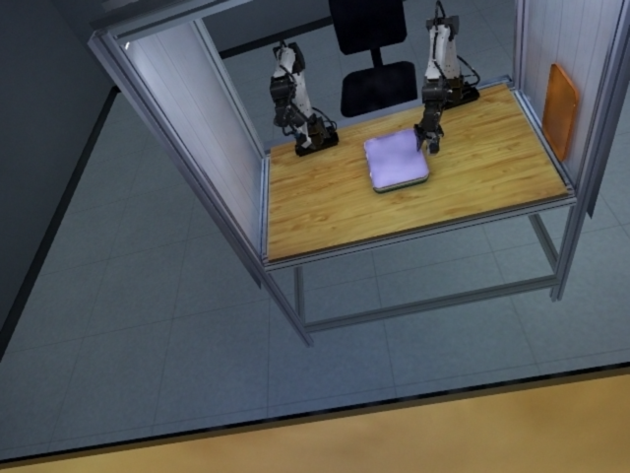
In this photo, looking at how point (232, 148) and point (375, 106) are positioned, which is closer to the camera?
point (232, 148)

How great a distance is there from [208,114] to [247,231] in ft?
1.494

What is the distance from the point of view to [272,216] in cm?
182.6

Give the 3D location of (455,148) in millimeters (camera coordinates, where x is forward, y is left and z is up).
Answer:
(1765, -551, 346)

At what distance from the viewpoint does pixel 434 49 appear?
1.527 metres

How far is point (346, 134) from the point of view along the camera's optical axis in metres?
2.019

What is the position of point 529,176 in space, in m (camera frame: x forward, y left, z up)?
(1.573, -0.749, 0.208)

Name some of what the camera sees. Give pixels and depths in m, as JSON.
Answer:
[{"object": "lavender plastic tray", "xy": [409, 165], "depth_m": 1.740}, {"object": "orange plastic tray", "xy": [559, 84], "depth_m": 1.539}]

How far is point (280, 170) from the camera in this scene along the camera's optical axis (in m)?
1.993

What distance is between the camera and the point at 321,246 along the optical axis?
164.8 cm

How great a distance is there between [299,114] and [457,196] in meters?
0.638

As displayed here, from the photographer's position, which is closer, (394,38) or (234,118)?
(234,118)

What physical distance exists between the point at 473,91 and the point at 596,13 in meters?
0.687

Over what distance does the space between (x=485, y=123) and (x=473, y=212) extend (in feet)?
1.540

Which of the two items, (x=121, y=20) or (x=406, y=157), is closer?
(x=121, y=20)

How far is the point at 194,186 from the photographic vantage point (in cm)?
135.6

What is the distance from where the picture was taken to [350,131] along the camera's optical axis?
6.633 ft

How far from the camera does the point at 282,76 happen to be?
1590 millimetres
